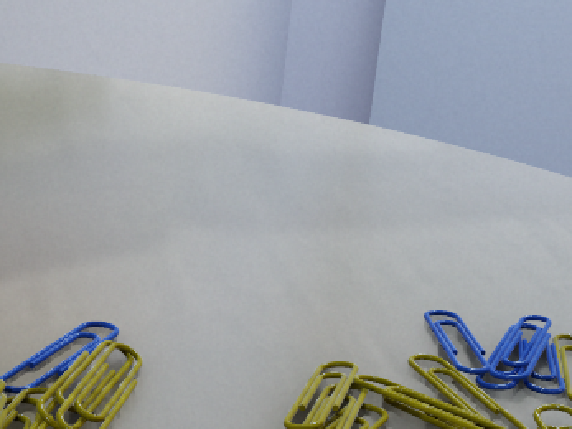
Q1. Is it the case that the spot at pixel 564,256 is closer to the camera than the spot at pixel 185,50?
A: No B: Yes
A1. B

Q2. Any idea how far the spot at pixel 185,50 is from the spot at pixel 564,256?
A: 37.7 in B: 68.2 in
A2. B

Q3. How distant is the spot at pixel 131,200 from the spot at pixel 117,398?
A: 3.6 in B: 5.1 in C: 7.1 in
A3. C

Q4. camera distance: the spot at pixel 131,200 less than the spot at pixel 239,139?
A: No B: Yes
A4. B

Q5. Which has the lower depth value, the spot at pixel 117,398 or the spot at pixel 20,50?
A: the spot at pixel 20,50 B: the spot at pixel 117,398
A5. B

